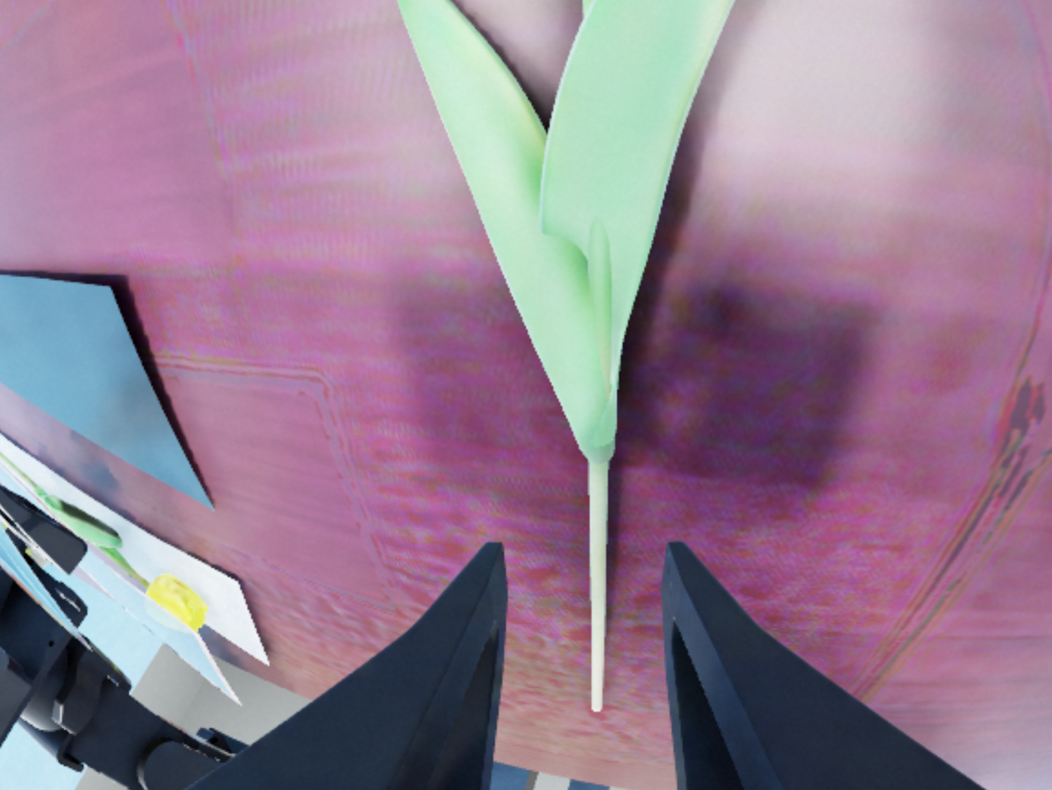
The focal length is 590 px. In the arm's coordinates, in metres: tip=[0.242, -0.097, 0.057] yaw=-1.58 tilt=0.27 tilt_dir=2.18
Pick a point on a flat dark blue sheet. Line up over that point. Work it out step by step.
Flat dark blue sheet: at (93, 363)
Where the gripper would land: (622, 423)
Offset right in the picture ≈ -0.209 m
Offset up in the picture ≈ -0.009 m, after correcting for the viewing angle (in raw pixels, the point is above the landing spot)
Picture right, in the arm's axes = (cos(yaw), sin(yaw)) = (cos(-1.58), sin(-1.58)) = (-0.009, -1.000)
Picture up, in the arm's axes = (-sin(yaw), cos(yaw)) = (1.000, -0.009)
Move = offset right × picture right + offset up × picture up = -0.209 × (-0.009, -1.000) + (-0.009) × (1.000, -0.009) = (-0.007, 0.209) m
Goal = tip + move = (0.242, -0.097) + (-0.007, 0.209) = (0.235, 0.112) m
Distance to move = √((-0.007)² + 0.209²) = 0.209 m
Already lined up (within 0.02 m)? 0.209 ≥ 0.02, so no
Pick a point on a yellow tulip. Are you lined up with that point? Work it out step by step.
Yellow tulip: at (173, 596)
Where the gripper would land: (622, 423)
Offset right in the picture ≈ -0.254 m
Offset up in the picture ≈ -0.175 m
Picture right, in the arm's axes = (cos(yaw), sin(yaw)) = (cos(-1.58), sin(-1.58)) = (-0.009, -1.000)
Picture up, in the arm's axes = (-sin(yaw), cos(yaw)) = (1.000, -0.009)
Move = offset right × picture right + offset up × picture up = -0.254 × (-0.009, -1.000) + (-0.175) × (1.000, -0.009) = (-0.173, 0.256) m
Goal = tip + move = (0.242, -0.097) + (-0.173, 0.256) = (0.069, 0.159) m
Distance to move = √((-0.173)² + 0.256²) = 0.309 m
Lined up (within 0.02 m)? 0.309 ≥ 0.02, so no
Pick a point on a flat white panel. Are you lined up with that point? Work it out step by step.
Flat white panel: at (224, 617)
Where the gripper would land: (622, 423)
Offset right in the picture ≈ -0.239 m
Offset up in the picture ≈ -0.208 m
Picture right, in the arm's axes = (cos(yaw), sin(yaw)) = (cos(-1.58), sin(-1.58)) = (-0.009, -1.000)
Picture up, in the arm's axes = (-sin(yaw), cos(yaw)) = (1.000, -0.009)
Move = offset right × picture right + offset up × picture up = -0.239 × (-0.009, -1.000) + (-0.208) × (1.000, -0.009) = (-0.206, 0.241) m
Goal = tip + move = (0.242, -0.097) + (-0.206, 0.241) = (0.036, 0.144) m
Distance to move = √((-0.206)² + 0.241²) = 0.317 m
Lined up (within 0.02 m)? 0.317 ≥ 0.02, so no
